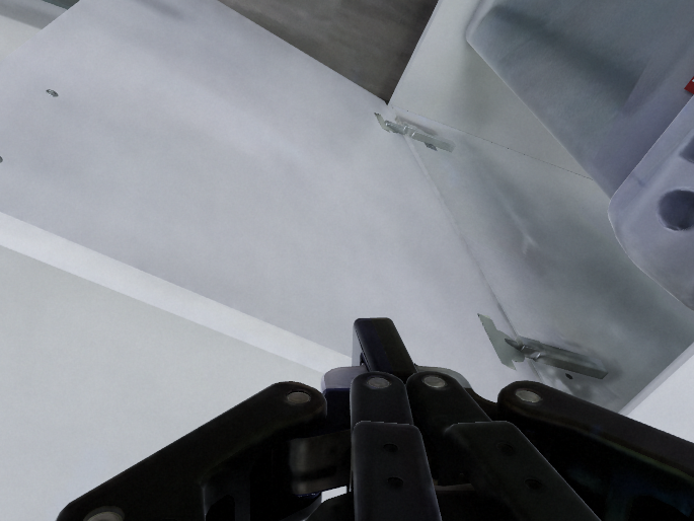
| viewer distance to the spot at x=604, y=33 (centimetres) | 58.7 |
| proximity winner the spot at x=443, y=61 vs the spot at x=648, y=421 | spot at x=648, y=421 |
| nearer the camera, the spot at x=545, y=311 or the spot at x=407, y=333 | spot at x=407, y=333 |
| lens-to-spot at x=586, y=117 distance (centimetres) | 57.2 |
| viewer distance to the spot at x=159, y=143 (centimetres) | 38.9 |
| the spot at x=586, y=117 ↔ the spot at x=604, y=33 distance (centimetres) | 8.7 |
